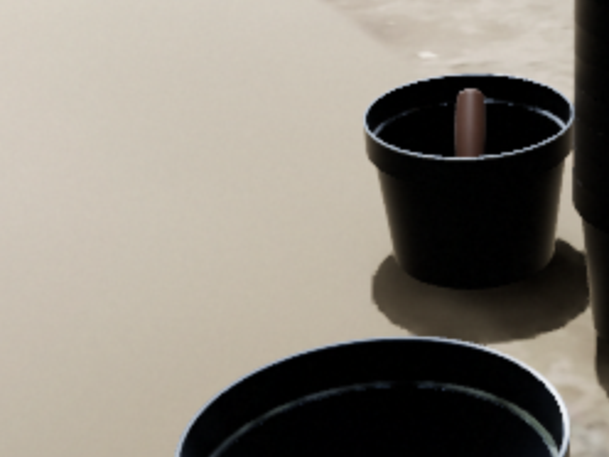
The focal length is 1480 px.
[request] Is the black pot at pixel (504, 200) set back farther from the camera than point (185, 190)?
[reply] no
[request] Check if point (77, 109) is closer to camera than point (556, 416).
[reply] no
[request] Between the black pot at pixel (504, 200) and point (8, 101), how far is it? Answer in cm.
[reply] 57
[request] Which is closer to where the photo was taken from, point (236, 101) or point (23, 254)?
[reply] point (23, 254)
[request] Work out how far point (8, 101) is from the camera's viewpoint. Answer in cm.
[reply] 135
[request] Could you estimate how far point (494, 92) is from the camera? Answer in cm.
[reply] 105
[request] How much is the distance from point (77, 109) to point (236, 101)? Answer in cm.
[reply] 14
